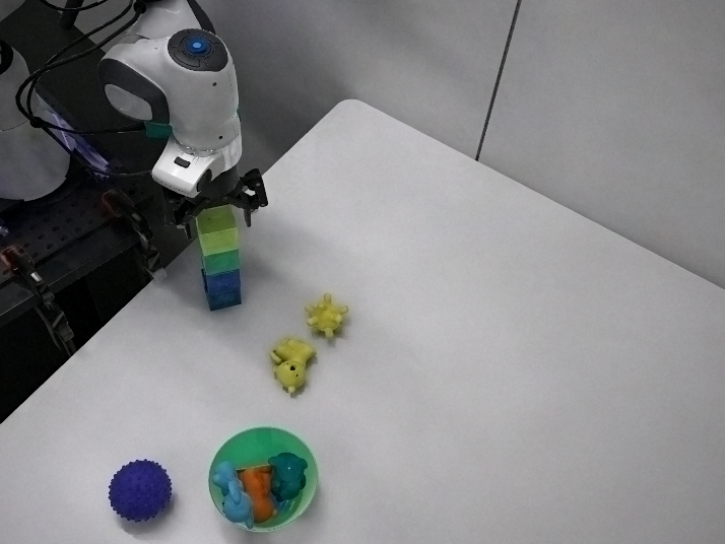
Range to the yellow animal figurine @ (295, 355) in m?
Roughly 1.27 metres
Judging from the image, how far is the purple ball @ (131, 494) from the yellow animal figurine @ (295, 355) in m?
Roughly 0.33 metres
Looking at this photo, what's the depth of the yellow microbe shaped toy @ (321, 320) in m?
Roughly 1.29 metres
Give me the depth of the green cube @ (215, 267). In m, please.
Roughly 1.25 metres
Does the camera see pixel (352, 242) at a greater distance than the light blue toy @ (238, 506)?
Yes
